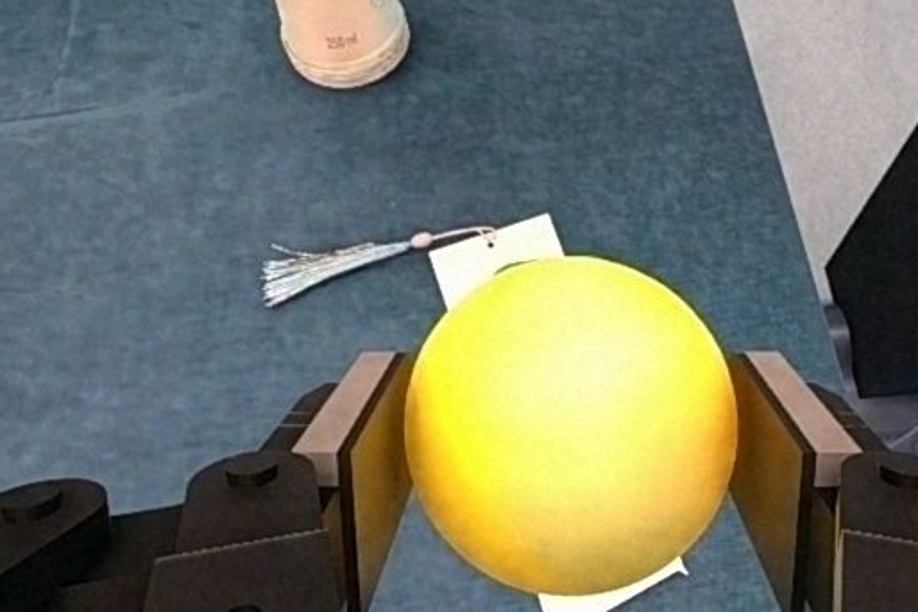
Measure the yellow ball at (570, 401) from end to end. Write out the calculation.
True size ≈ 4.6 cm
Endpoints: (570, 258), (570, 597)
Size in the image = 597 − 258 = 339 px
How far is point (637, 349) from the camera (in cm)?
10.3
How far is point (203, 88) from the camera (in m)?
0.489
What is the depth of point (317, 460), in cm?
8.8
